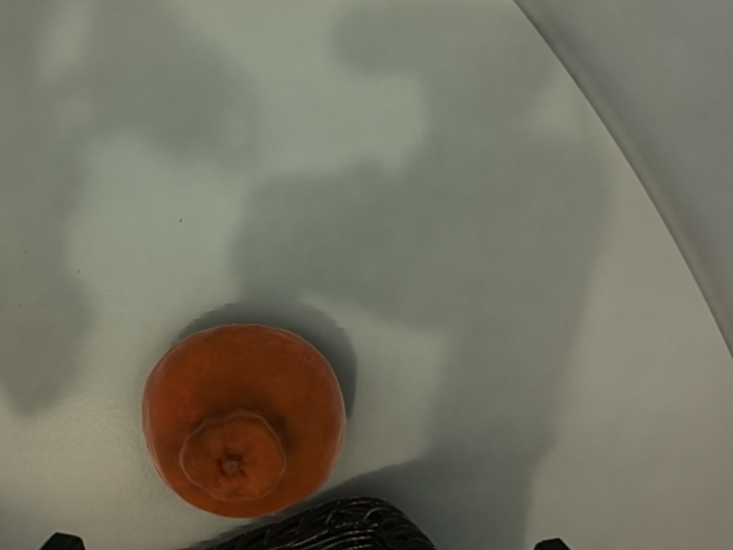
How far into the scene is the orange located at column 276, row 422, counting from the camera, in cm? Roughly 20.5 cm from the viewpoint.
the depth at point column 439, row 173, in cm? 27.6 cm or so.
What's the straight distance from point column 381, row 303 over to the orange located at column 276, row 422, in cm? 8.8 cm or so.
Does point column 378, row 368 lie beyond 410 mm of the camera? No
